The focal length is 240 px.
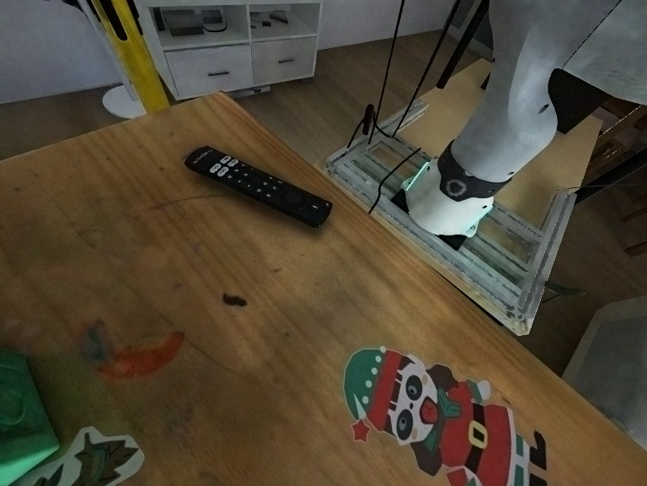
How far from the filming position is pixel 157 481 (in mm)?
141

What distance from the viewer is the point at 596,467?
18.2cm

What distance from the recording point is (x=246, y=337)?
0.186 meters

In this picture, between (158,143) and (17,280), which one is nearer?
(17,280)

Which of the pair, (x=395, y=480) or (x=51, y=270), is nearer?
(x=395, y=480)

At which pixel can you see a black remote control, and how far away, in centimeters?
[304, 206], 23.7 centimeters

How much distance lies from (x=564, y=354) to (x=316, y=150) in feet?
6.165

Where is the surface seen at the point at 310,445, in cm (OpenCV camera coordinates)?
(-0.9, 13.7, 16.0)

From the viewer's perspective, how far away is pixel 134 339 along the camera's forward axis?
0.173 meters

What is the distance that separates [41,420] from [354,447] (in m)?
0.192

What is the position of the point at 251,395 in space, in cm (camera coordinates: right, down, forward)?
(-5.1, 10.8, 16.8)

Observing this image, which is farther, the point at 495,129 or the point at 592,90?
the point at 592,90

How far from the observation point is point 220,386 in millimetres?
168

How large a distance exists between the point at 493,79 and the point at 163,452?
502 millimetres

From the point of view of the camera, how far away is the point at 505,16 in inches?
10.69

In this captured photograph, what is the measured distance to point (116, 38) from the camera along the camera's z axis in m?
0.485

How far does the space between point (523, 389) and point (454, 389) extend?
64mm

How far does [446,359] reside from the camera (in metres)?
0.203
